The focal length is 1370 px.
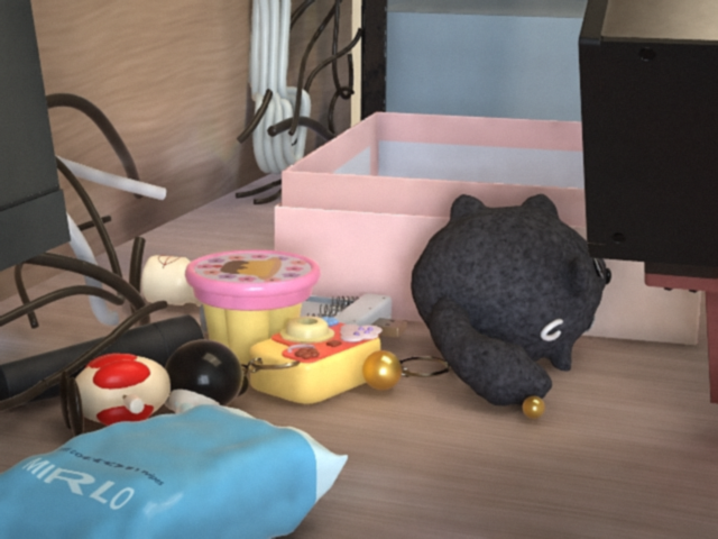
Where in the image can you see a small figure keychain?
(198, 364)

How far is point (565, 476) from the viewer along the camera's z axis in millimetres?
471

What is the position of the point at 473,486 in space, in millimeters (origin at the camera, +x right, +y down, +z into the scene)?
(39, 73, 462)

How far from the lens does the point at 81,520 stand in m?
0.374

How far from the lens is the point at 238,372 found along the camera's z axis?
516 millimetres

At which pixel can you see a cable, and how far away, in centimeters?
(108, 341), 53.9 centimeters

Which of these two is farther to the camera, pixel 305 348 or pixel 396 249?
pixel 396 249

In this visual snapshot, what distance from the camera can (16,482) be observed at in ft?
1.291

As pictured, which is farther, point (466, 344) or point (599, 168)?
point (466, 344)

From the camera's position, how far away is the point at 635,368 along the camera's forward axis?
58.0cm

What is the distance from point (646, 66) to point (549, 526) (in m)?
0.149

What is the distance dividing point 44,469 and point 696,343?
12.73 inches

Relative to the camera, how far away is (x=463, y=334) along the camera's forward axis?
542mm

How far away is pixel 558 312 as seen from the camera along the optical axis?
0.561 meters

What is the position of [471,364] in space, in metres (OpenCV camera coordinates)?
(0.044, 0.037, 0.531)

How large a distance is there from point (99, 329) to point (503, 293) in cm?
19.0

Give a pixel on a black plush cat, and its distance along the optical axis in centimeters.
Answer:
(499,321), 55.9 centimeters

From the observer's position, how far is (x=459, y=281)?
0.560 metres

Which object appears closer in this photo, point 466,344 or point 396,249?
point 466,344

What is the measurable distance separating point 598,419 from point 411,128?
1.079 ft
